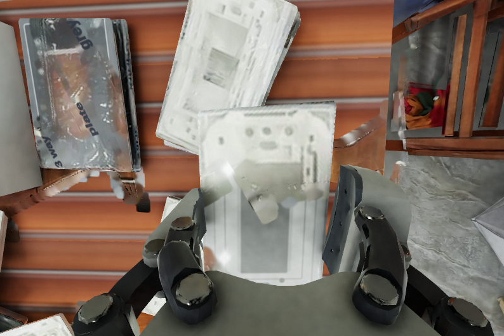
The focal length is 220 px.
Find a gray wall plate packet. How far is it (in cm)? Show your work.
Location: (84, 60)
Edge pixels: (65, 18), (86, 170)
Span in the image = sqrt((86 - 65)**2 + (170 - 18)**2) = 153 px
True span ~ 12.4 cm
Depth = focal length * true span / span in the image = 220 * 12.4 / 153 = 17.8 cm
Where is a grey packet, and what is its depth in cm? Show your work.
Location: (122, 25)
Edge pixels: (118, 19), (139, 171)
Span in the image = sqrt((139 - 118)**2 + (171 - 19)**2) = 153 px
True span ~ 13.2 cm
Depth = focal length * true span / span in the image = 220 * 13.2 / 153 = 19.0 cm
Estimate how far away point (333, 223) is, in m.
0.116
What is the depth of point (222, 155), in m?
0.119
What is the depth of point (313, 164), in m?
0.122
